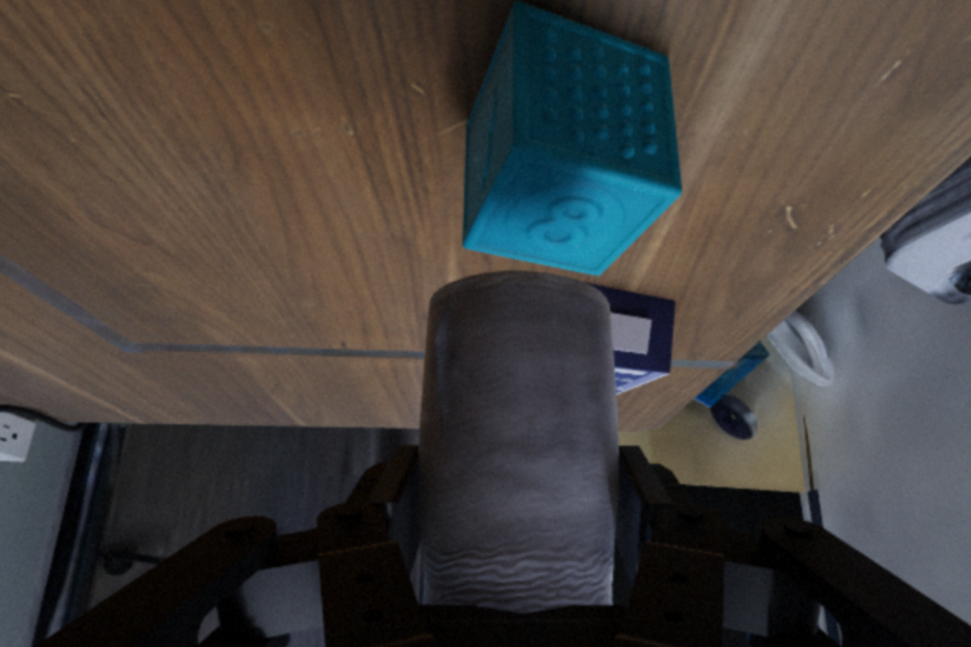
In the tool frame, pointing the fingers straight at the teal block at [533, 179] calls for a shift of 5 millimeters to the right and 79 millimeters up.
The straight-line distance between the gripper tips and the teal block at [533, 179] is 89 millimeters.
